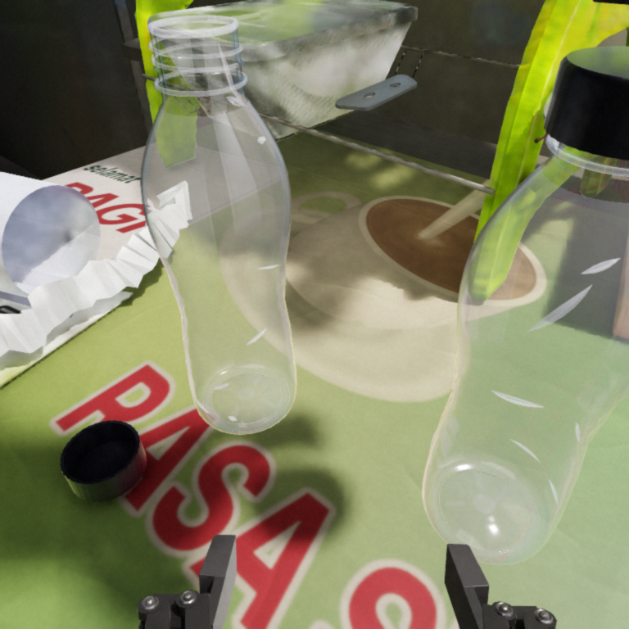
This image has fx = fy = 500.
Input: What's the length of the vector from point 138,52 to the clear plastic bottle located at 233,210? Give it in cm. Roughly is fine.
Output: Approximately 76cm.
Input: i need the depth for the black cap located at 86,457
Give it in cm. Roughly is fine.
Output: It's about 28cm away.
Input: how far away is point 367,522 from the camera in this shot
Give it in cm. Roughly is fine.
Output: 25cm, roughly.
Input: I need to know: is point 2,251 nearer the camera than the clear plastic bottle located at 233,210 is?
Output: no
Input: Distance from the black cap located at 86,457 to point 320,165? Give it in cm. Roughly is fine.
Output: 44cm or so.
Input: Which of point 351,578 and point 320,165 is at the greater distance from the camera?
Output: Point 320,165 is further away.
